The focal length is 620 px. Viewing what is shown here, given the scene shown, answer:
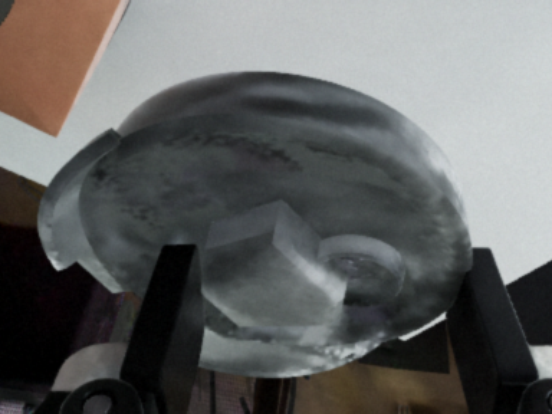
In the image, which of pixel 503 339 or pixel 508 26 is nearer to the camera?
pixel 503 339

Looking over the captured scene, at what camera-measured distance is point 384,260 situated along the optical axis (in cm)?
12.1

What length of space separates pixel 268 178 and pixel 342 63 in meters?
0.332

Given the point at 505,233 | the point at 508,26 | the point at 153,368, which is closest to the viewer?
the point at 153,368

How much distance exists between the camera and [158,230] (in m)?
0.138

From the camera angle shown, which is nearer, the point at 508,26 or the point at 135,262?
the point at 135,262

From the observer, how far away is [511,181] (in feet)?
1.620

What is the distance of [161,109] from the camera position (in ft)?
0.363

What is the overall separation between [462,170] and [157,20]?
0.260 m

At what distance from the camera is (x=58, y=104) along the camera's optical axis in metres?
0.336

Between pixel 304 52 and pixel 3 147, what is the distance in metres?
0.298

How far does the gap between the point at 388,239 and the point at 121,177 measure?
5.5cm

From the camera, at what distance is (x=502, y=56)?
40.6 centimetres

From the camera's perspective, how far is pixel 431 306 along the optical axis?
0.439 feet

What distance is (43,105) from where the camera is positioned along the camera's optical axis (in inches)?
13.29

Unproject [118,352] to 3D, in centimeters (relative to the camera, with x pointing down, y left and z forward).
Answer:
(2.6, 2.7, 11.0)

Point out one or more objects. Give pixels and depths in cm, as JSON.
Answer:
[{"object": "grey disc", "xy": [342, 199], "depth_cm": 11.8}]

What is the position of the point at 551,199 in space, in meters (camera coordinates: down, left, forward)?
(-0.007, -0.229, 0.501)
